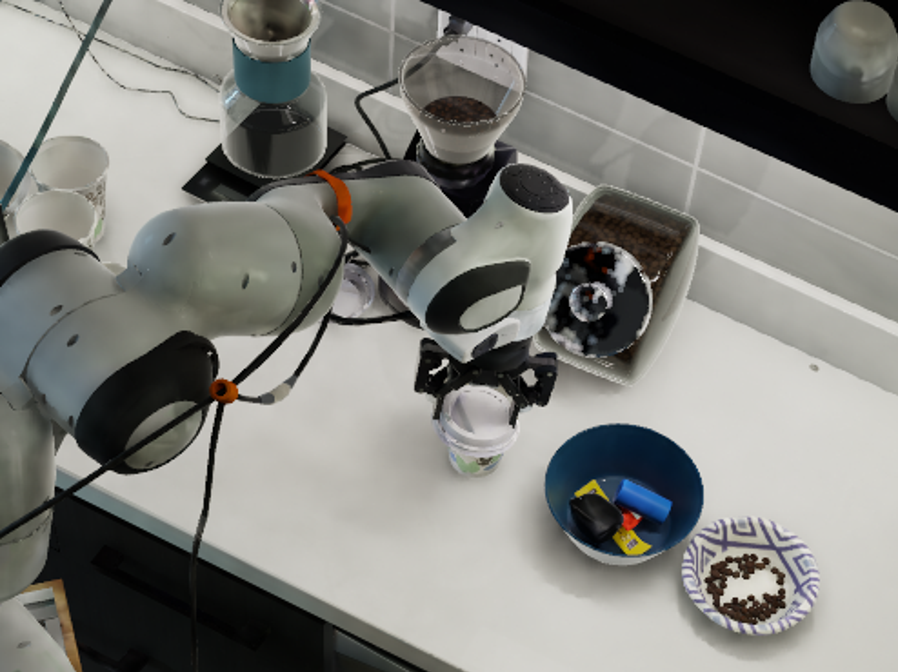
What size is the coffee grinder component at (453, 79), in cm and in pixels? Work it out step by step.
True size ≈ 13.4 cm
Edges: (399, 79), (525, 79)
Size in pixels = 525 - 399 = 126 px
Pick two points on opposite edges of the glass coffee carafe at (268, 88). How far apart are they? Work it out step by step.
True size ≈ 12.3 cm
Edges: (220, 88), (325, 88)
Size in pixels = 325 - 220 = 105 px
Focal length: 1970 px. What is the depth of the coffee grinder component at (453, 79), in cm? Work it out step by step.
Distance from the camera = focal length · true size / size in pixels = 1970 · 13.4 / 126 = 209.5 cm
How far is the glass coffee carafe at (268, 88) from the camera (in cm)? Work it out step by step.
Distance from the camera = focal length · true size / size in pixels = 1970 · 12.3 / 105 = 230.8 cm
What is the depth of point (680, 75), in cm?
170.1
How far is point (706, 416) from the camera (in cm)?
230.8
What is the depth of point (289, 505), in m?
2.15
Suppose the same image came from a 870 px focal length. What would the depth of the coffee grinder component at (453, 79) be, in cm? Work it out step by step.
Distance from the camera = focal length · true size / size in pixels = 870 · 13.4 / 126 = 92.5 cm
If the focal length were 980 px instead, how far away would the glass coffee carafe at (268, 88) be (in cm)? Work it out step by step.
Distance from the camera = focal length · true size / size in pixels = 980 · 12.3 / 105 = 114.8 cm
